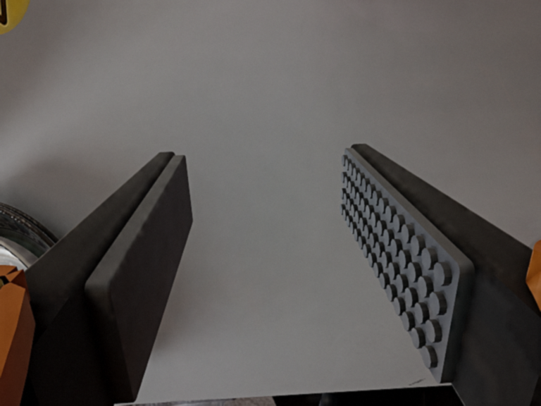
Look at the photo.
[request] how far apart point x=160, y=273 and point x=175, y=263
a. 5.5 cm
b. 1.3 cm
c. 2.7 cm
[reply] b
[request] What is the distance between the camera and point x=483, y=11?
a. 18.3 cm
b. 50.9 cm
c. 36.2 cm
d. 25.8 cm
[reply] a
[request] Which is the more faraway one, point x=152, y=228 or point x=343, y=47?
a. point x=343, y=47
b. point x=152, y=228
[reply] a
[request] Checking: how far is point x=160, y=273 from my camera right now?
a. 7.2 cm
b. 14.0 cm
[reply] a
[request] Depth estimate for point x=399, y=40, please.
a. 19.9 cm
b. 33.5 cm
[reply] a
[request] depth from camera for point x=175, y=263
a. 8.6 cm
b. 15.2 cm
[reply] a
